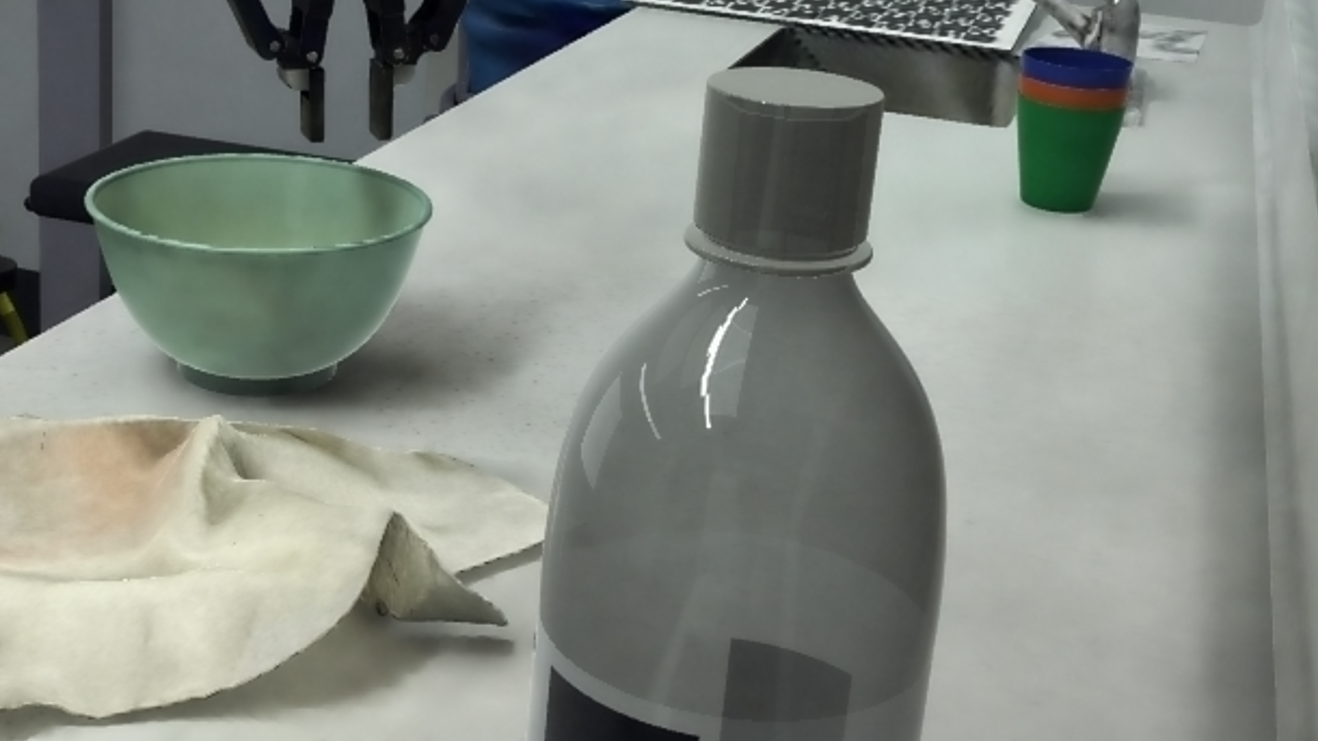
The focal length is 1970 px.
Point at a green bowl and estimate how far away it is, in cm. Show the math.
Position in the image: (208, 277)
Edges: (110, 275), (408, 275)
Span in pixels = 408 - 110 = 298 px
Real span: about 13.9 cm
Distance from the camera = focal length * real span / span in pixels = 1970 * 13.9 / 298 = 91.9 cm
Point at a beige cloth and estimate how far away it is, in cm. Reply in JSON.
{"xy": [100, 621], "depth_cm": 70.7}
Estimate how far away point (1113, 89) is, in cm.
134.8
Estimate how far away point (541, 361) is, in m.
1.028
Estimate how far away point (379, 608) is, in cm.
74.7
